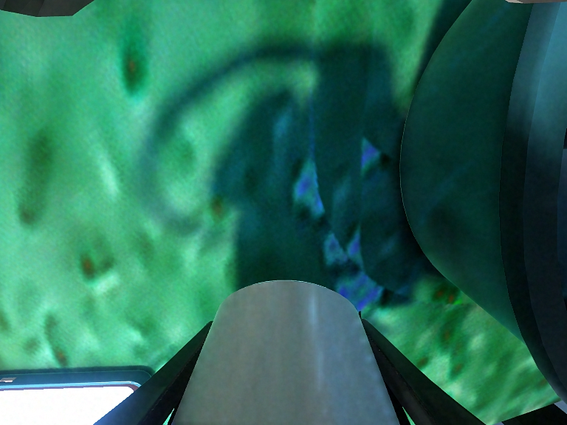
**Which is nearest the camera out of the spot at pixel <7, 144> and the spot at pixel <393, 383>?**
The spot at pixel <393, 383>

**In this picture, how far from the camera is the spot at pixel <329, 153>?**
10.8 cm

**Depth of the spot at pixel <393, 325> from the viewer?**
13.0 cm

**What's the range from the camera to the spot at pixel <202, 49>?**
9.6 cm

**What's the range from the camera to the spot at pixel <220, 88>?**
10.0 cm

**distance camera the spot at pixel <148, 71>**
9.7 cm

